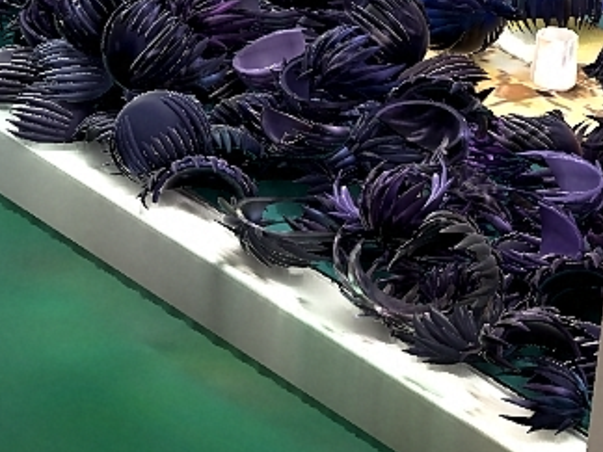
<question>Quick check: how far is the point at (490,181) from the point at (196,423)? (in centimeters) Reply in plain English.</question>
<answer>It comes to 22 centimeters.</answer>
<question>How far is the point at (196,423) from me, looking through this camera? (in centimeters) Reply in plain English.</question>
<answer>About 182 centimeters.</answer>
<question>Is the point at (248,287) nearer to the camera than the point at (479,51), or the other way round? Reply in plain English.</question>
<answer>The nearer one is the point at (248,287).</answer>
<question>So how far away from us is the point at (354,162) in this picture? (in centimeters) Reply in plain English.</question>
<answer>Depth: 201 centimeters.</answer>
<question>From where this photo was taken, how far away is the point at (402,53)? (in centimeters) Reply in plain English.</question>
<answer>206 centimeters from the camera.</answer>
<question>Along the viewing direction, how far away is the point at (490,181)? (in centimeters) Reply in plain English.</question>
<answer>193 centimeters, roughly.</answer>
